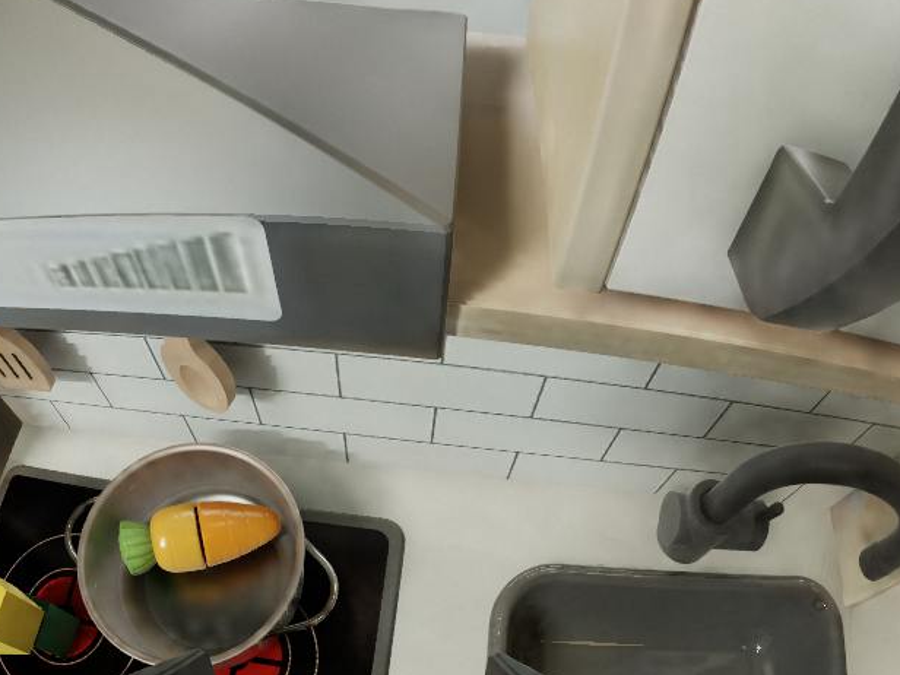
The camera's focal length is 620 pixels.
**How far are the fingers' ends from the wooden spoon seen at (177,352)?
[A] 30.9 centimeters
[B] 18.4 centimeters**
B

**I need to center on the tap spout seen at (801,468). Shift left or right?
[A] right
[B] left**
A

**What left-right shift would put the TCP in line with the toy carrot seen at (233,529)?
[A] right: 7.1 centimeters
[B] left: 7.1 centimeters**
B

**Along the approach axis only, how far from the fingertips to the wooden slotted spatula seen at (21,364)?
[A] 18.8 centimeters
[B] 8.6 centimeters**
A

